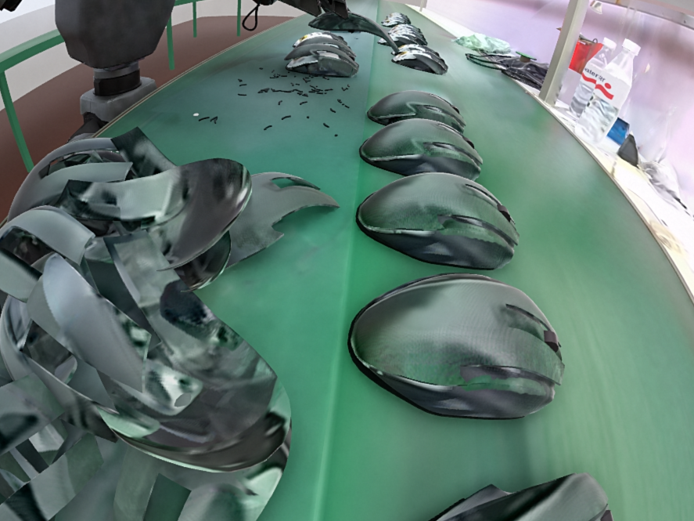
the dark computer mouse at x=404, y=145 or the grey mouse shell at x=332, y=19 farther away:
The grey mouse shell.
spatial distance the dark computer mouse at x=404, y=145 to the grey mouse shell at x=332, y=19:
24.1 cm.
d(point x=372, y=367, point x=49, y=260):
15.5 cm.
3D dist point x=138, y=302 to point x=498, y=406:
17.1 cm.
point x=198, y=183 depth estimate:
16.8 cm.
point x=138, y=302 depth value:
13.2 cm.
